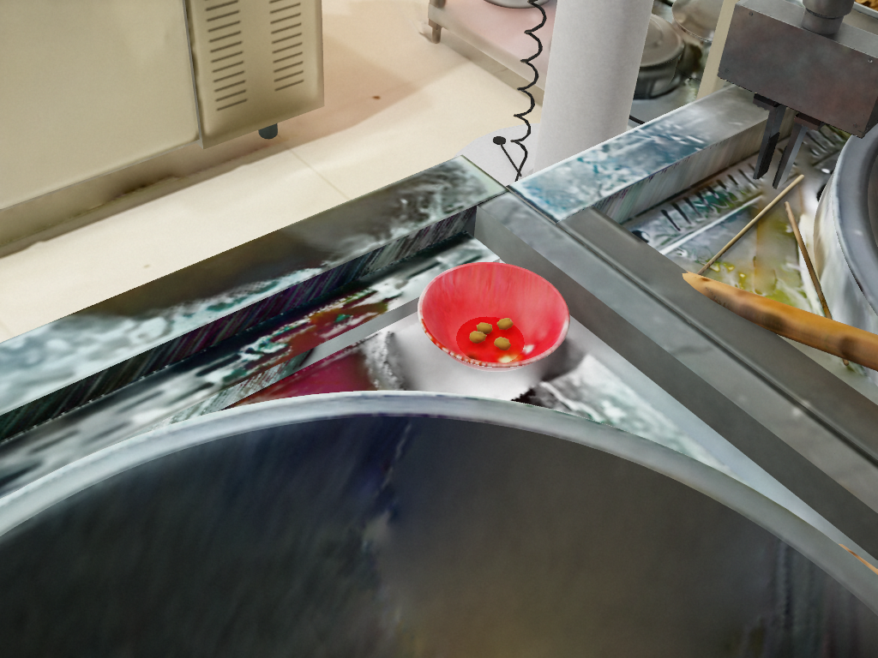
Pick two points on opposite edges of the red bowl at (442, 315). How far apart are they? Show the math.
True span ~ 14.6 cm
Opposite edges: (418, 317), (570, 317)
Span in pixels = 570 - 418 = 152 px
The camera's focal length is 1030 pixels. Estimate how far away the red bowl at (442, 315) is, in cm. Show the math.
Depth = focal length * true span / span in pixels = 1030 * 14.6 / 152 = 98.9 cm
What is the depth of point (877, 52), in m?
0.973
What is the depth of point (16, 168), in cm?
207.2
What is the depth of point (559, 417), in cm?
86.9
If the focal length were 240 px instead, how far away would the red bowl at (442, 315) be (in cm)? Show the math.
Depth = focal length * true span / span in pixels = 240 * 14.6 / 152 = 23.1 cm
